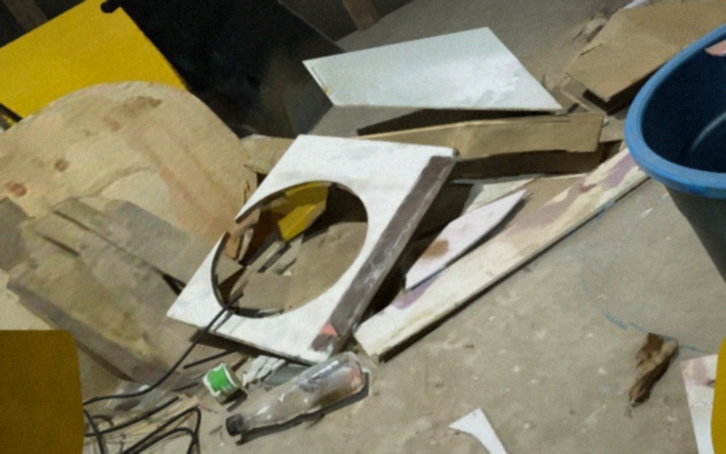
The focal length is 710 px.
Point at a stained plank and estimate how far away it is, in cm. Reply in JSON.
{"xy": [471, 286], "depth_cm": 105.6}
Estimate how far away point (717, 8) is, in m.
1.262
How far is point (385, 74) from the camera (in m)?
1.574
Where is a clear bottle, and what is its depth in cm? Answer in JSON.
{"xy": [348, 381], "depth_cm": 98.4}
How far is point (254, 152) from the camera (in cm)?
175.6
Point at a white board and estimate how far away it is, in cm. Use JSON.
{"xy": [326, 320], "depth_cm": 114.5}
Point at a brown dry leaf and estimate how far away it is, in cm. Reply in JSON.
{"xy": [657, 348], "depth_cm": 78.2}
